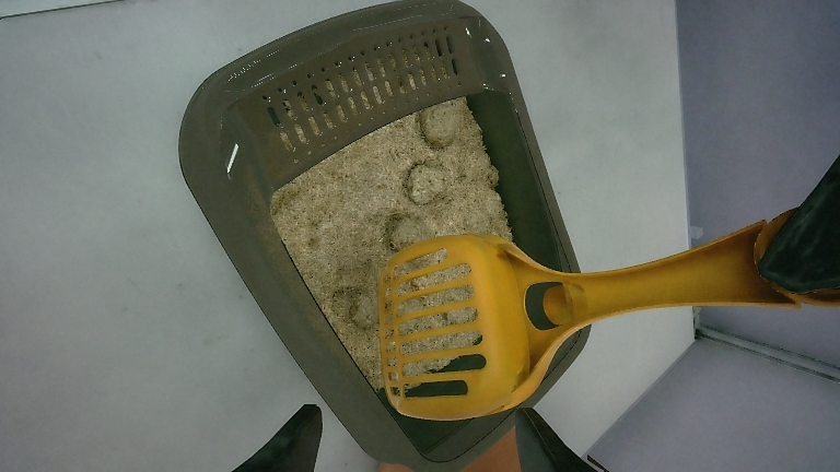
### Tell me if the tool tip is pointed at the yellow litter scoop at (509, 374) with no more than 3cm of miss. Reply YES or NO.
NO

